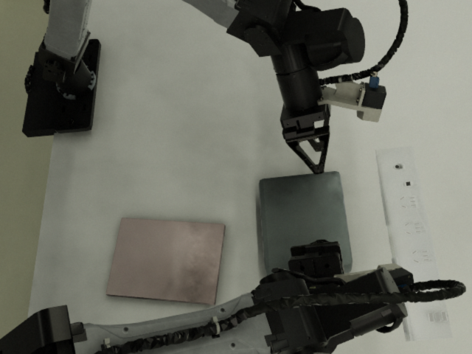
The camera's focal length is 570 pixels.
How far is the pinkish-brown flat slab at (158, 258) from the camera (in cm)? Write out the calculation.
True span: about 17.6 cm
Edges: (113, 255), (220, 264)
Span in the image = sqrt((220 - 113)^2 + (264 - 255)^2) = 107 px
Distance = focal length * true span / span in the image = 570 * 17.6 / 107 = 93.8 cm
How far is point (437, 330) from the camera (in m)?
0.821
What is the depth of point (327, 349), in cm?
58.4
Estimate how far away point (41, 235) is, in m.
0.977
